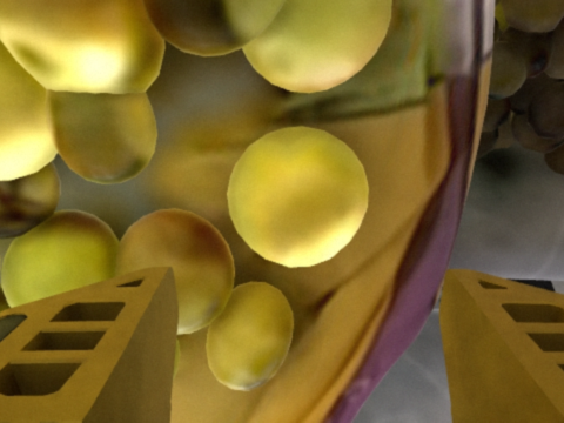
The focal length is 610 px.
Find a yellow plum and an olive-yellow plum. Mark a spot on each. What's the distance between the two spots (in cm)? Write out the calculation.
Yellow plum: pixel (307, 199), depth ≈ 15.5 cm
Olive-yellow plum: pixel (101, 134), depth ≈ 13.3 cm
Difference in the image plane ≈ 4.8 cm
Depth difference = 15.5 − 13.3 = 2.2 cm
Distance = √(difference in the image plane² + depth difference²) = √(4.8² + 2.2²) = 5.3 cm
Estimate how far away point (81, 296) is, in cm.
11.1
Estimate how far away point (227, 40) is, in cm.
12.5
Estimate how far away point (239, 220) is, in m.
0.164
